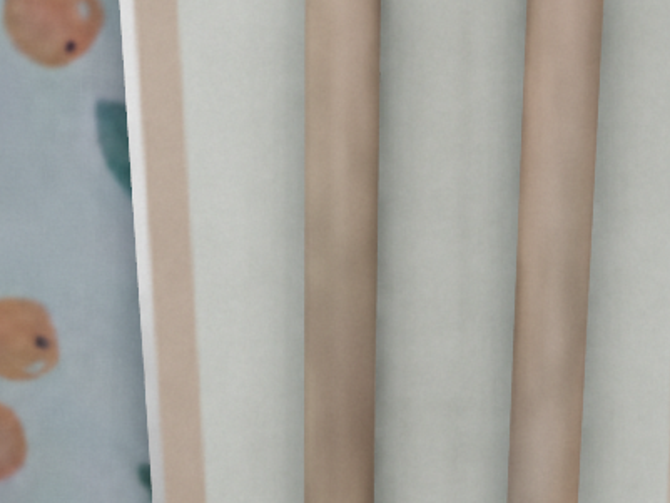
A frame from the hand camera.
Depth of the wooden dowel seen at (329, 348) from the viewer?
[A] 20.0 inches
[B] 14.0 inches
[B]
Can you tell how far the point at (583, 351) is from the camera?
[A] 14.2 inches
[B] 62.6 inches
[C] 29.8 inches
[A]
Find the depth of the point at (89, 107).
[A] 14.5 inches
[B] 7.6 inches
[A]
